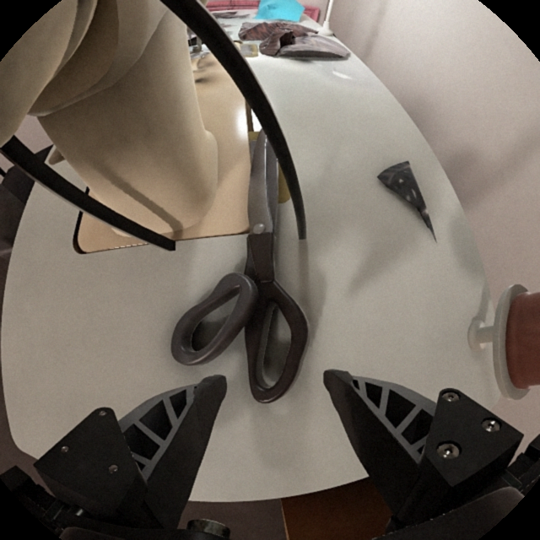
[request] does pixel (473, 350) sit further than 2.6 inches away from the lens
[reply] yes
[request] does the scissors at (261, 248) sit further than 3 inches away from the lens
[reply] yes
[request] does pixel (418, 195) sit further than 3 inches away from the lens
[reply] yes
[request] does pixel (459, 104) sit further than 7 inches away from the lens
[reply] yes
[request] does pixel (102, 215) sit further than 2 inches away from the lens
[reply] yes
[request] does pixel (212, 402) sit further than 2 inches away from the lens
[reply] yes
